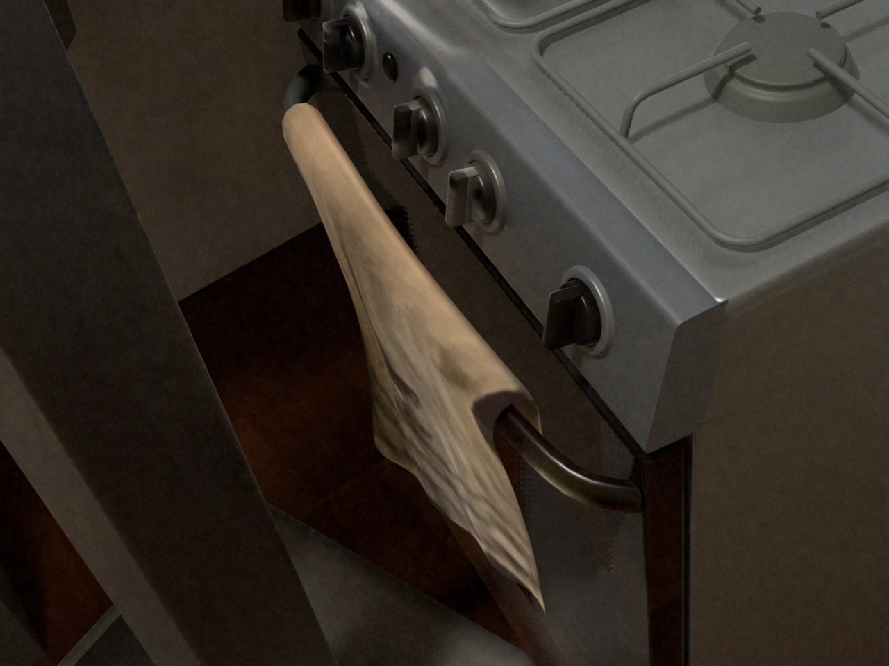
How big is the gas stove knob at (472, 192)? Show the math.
True span ~ 2.9 cm
Endpoints: (447, 196), (494, 190)
Span in the image = sqrt((494 - 447)**2 + (196 - 190)**2) = 47 px
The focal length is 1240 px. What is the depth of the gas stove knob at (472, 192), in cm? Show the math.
Distance = focal length * true span / span in the image = 1240 * 2.9 / 47 = 76.5 cm
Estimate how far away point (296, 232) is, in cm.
203.3
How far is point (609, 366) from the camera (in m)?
0.688
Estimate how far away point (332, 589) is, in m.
1.366
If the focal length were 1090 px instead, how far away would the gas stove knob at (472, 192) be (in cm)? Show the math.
Distance = focal length * true span / span in the image = 1090 * 2.9 / 47 = 67.3 cm
